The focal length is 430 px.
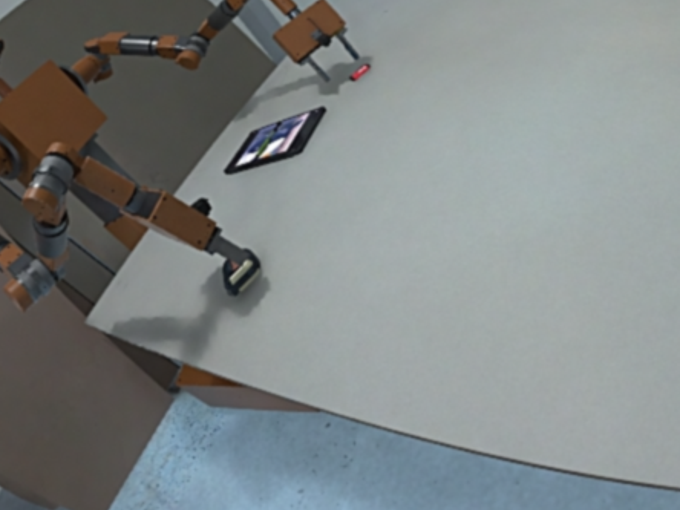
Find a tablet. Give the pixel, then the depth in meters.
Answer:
[293, 127], 0.968 meters

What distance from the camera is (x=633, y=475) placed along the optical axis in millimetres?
252

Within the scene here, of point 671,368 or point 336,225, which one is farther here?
point 336,225

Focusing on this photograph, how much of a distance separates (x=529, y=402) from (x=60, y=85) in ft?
4.13

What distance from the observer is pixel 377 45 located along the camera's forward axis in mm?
1099

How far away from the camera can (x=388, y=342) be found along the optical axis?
1.527 ft

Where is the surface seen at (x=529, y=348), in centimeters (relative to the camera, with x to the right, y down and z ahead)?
(18.4, 8.5, 37.6)

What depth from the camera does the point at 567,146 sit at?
511mm

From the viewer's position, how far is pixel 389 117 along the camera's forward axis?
31.21 inches

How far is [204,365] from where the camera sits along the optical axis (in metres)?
0.59

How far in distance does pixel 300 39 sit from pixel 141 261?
66.9cm

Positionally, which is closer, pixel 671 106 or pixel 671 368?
pixel 671 368

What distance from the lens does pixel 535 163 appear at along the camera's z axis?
523mm

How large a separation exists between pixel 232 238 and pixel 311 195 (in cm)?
18.0

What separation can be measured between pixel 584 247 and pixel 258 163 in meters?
0.73

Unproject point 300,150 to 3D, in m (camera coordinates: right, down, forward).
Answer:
(-0.078, -0.219, 0.879)

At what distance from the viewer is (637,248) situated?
373mm

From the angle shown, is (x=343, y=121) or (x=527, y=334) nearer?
(x=527, y=334)
